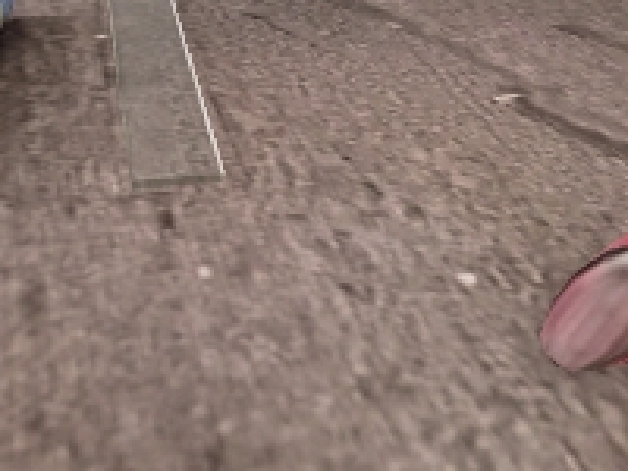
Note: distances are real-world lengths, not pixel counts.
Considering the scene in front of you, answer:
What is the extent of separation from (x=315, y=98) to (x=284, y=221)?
6.0cm

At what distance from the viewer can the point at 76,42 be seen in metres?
0.165

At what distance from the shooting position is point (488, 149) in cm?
17.7

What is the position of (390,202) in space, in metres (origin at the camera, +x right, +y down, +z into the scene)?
(0.018, -0.010, 0.148)

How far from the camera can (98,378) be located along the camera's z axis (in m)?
0.092

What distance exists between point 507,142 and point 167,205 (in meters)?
0.116

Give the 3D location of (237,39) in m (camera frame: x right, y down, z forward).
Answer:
(-0.032, -0.075, 0.190)

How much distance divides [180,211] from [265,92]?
6.4 cm

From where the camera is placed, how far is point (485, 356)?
121 millimetres

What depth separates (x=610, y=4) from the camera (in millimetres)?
297

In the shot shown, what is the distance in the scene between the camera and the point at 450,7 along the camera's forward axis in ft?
0.828

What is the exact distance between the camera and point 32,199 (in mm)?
116

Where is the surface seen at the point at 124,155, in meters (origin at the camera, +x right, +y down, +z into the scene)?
(-0.054, -0.023, 0.134)

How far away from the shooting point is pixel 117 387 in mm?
92

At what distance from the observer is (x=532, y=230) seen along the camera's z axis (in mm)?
154
